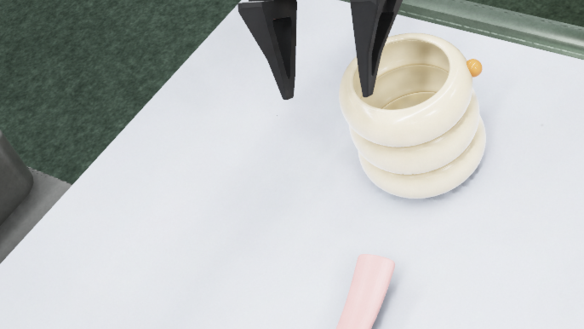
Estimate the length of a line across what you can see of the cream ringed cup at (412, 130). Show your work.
Actual size: about 12.9 cm
Edge pixels: (408, 33), (416, 198)
Size in the image = sqrt((416 - 408)^2 + (198 - 33)^2) = 165 px
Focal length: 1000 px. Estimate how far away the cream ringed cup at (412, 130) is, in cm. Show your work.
Depth = focal length * actual size / size in the image = 1000 * 12.9 / 165 = 78.2 cm
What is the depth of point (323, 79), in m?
0.92
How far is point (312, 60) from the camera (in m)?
0.94
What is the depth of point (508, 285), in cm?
72.0
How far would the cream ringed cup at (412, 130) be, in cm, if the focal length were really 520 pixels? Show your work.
Depth = focal length * actual size / size in the image = 520 * 12.9 / 165 = 40.7 cm
